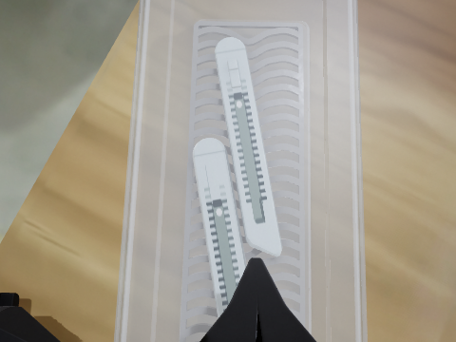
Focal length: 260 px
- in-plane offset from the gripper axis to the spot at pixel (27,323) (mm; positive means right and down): -116, 45
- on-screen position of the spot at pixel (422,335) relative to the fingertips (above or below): below
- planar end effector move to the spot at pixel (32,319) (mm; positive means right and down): -116, 47
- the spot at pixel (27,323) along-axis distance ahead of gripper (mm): 10
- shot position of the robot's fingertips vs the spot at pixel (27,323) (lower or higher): higher
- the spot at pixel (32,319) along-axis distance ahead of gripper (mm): 14
